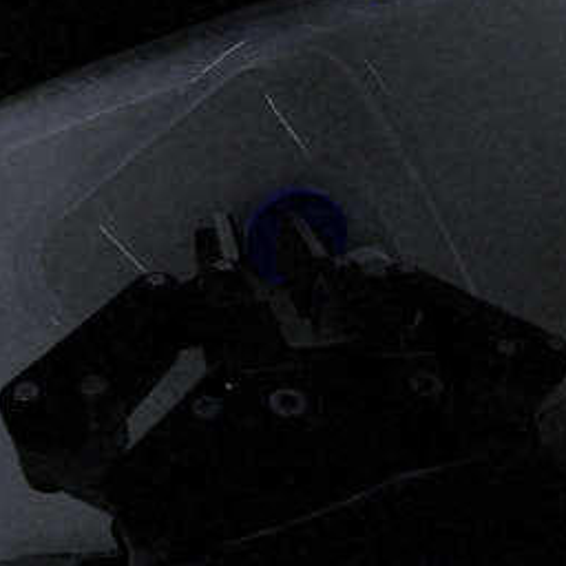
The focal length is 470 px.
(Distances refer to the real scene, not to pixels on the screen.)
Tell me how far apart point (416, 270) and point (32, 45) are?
1.03 meters

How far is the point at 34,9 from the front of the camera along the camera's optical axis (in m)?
0.78

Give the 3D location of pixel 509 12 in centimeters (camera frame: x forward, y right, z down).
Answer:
(16.5, 10.6, -10.7)

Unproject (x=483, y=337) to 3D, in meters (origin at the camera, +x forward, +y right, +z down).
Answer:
(0.112, 0.051, 0.015)

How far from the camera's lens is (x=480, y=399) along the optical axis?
0.299ft

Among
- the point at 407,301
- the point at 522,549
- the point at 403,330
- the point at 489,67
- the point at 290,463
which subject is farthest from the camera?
the point at 489,67

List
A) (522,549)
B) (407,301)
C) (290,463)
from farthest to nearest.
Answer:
(407,301) → (290,463) → (522,549)

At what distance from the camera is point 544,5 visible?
0.17m

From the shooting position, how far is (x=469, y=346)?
0.381 ft

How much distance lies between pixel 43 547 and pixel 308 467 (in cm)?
32.7

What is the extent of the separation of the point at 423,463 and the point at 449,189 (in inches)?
5.92

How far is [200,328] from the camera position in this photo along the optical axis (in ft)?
0.40

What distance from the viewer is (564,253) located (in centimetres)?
24.6

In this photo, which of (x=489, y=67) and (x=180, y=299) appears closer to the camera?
(x=180, y=299)

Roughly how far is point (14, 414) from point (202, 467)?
0.111 ft

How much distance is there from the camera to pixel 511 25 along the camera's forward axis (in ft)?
0.55

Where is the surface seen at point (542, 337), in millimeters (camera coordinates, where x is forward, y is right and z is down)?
(107, 66, 16)

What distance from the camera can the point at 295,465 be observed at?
75 mm

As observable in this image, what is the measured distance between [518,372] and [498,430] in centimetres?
2.9

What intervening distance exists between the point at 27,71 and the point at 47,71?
0.05m

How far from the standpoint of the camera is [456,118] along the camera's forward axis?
18.3 centimetres
